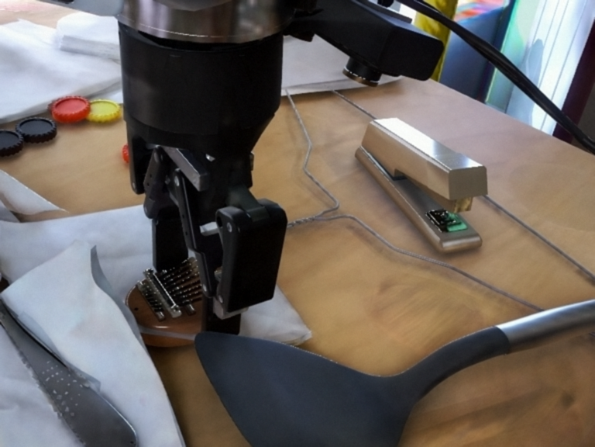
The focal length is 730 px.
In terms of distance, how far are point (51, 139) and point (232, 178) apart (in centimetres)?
30.2

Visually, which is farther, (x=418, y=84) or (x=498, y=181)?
(x=418, y=84)

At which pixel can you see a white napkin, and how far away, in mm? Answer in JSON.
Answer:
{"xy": [108, 343], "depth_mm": 396}

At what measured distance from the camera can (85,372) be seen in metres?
0.397

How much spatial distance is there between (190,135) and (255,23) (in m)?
0.060

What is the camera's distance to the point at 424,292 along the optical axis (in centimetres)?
49.8

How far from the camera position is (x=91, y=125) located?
0.625 m

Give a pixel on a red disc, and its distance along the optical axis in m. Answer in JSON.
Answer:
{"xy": [79, 110], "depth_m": 0.624}

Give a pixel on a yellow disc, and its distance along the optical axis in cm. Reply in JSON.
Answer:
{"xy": [108, 107], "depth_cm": 64.1}

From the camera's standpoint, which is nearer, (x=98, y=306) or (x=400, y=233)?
(x=98, y=306)

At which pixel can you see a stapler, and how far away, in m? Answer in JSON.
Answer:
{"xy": [437, 191], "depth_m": 0.526}

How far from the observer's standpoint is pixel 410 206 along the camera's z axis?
0.562 meters

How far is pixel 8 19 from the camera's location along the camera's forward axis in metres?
0.782

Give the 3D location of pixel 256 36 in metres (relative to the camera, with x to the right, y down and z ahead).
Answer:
(-0.017, -0.078, 0.309)

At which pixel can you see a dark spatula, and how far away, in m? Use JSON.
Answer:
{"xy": [376, 412], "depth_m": 0.400}

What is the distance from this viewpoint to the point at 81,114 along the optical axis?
620 millimetres

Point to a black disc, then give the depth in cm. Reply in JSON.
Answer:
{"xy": [29, 133], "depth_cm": 59.2}

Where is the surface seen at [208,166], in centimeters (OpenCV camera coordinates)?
(-4.2, -2.7, 34.6)

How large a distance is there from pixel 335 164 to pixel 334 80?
0.144 metres

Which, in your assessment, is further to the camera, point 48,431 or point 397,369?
point 397,369

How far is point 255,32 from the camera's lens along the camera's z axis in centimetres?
30.8

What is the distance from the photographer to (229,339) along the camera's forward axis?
1.288 feet

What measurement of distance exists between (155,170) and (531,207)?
1.117 ft
